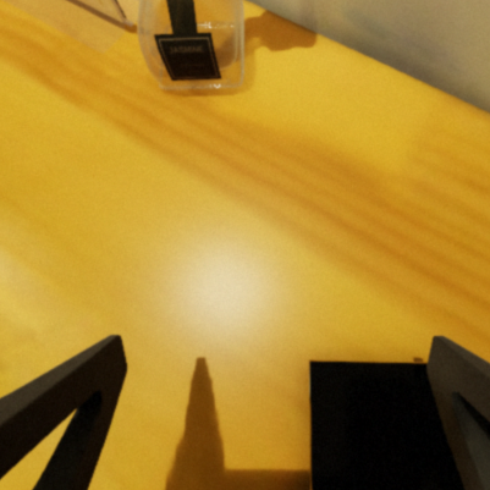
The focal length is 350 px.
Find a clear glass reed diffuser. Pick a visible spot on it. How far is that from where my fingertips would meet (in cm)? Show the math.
Where the fingertips would meet: at (277, 352), depth: about 10.5 cm
Clear glass reed diffuser: at (191, 26), depth: about 17.2 cm
Ahead = object depth - fingertip depth = 17.2 - 10.5 = 6.7 cm
Right of the fingertips: about -4.3 cm
Down from the fingertips: about -13.4 cm
Distance = sqrt(ahead^2 + right^2 + down^2) = sqrt(6.7^2 + (-4.3)^2 + (-13.4)^2) = 15.6 cm
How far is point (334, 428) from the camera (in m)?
0.139
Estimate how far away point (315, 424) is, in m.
0.140
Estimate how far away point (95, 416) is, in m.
0.089
